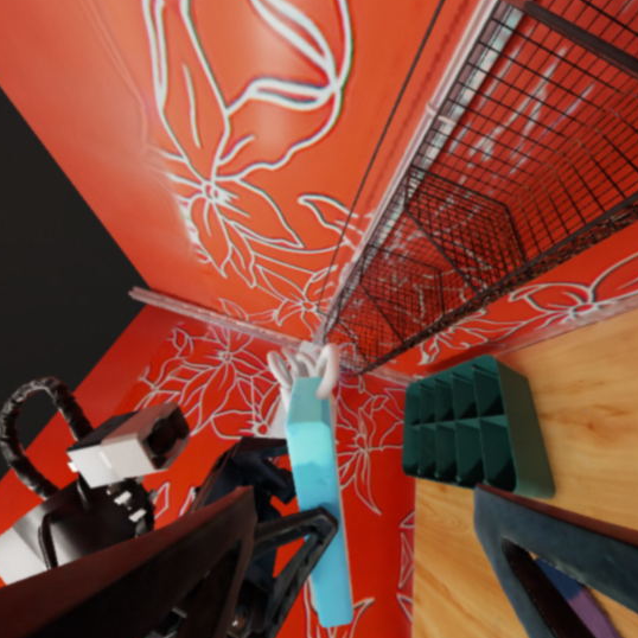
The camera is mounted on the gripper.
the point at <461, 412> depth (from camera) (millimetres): 446
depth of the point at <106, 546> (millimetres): 155
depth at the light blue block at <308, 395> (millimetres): 128
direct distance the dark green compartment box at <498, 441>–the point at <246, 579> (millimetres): 455
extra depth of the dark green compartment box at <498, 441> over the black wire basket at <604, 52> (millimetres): 283
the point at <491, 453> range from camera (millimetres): 353
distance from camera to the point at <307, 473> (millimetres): 110
